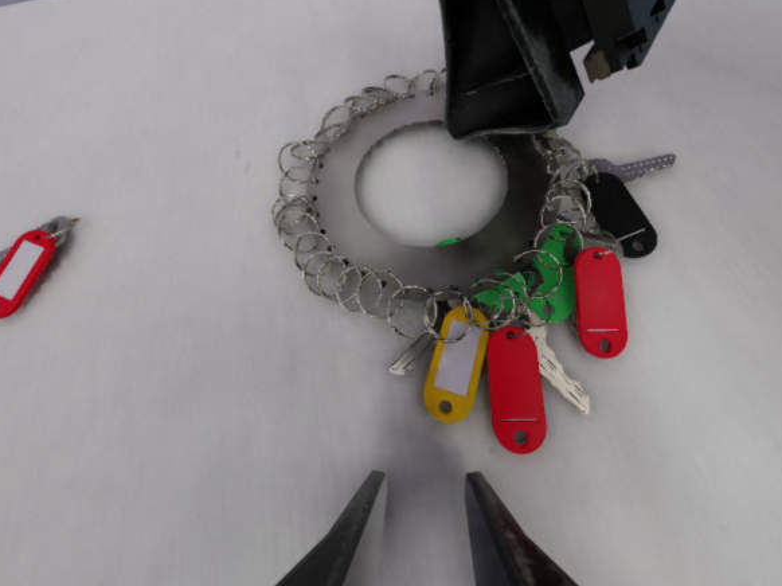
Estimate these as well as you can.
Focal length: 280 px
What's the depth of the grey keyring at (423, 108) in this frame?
178 mm.

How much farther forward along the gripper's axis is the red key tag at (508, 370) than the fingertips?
31 mm.

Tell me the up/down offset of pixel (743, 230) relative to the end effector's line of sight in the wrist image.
62 mm up.

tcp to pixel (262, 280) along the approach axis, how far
70 mm.

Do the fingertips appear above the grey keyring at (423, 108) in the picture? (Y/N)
N.

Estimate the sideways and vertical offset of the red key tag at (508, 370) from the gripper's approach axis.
35 mm right / 14 mm up.

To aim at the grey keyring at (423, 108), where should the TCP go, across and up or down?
1 mm left / 124 mm up.

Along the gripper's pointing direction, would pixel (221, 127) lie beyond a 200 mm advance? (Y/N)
N.

